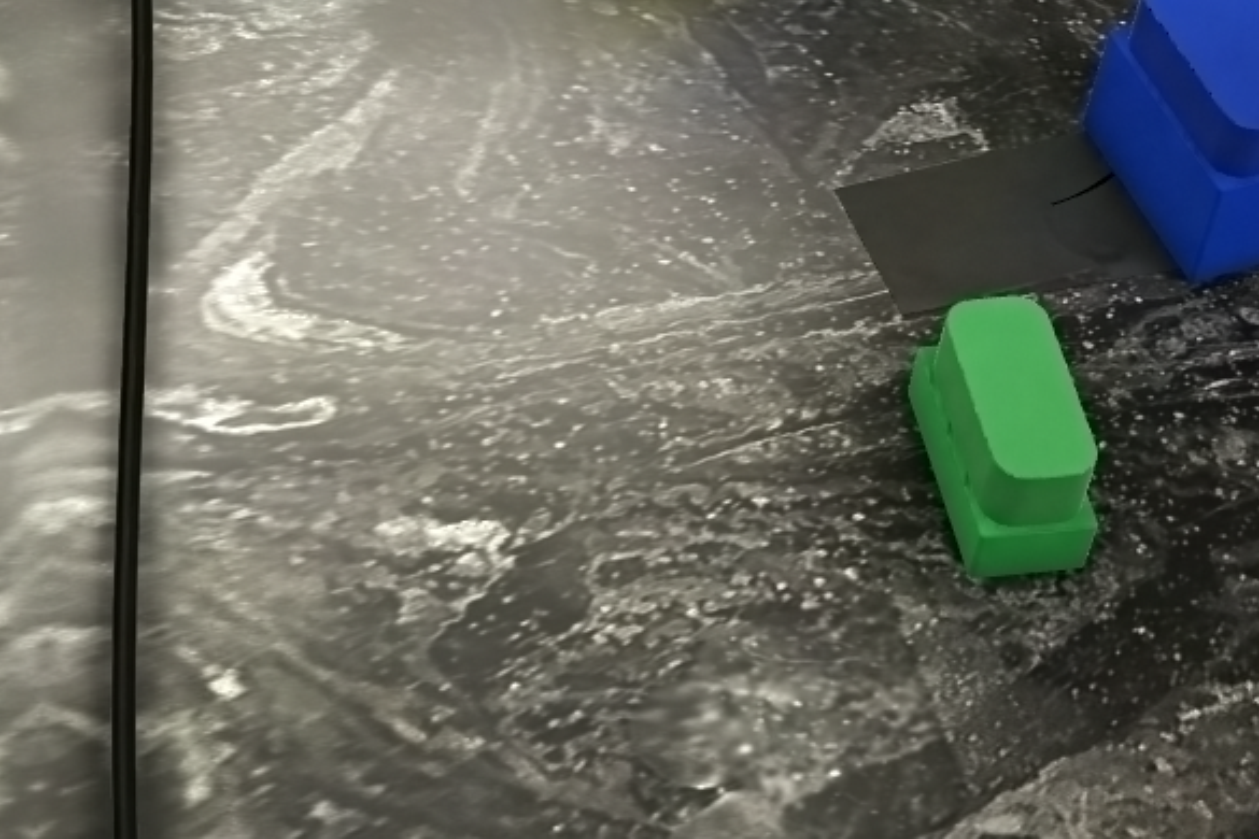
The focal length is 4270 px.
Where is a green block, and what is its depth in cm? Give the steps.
Position in the image: (993, 474)
Edge pixels: (962, 301), (1051, 569)
Apparent span = √((1051 − 962)² + (569 − 301)²) = 282 px
Actual span ≈ 7.3 cm
Distance = focal length × actual span / apparent span = 4270 × 7.3 / 282 = 110.5 cm
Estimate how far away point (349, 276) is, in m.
1.167
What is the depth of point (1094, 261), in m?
1.182
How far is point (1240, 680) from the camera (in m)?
1.086
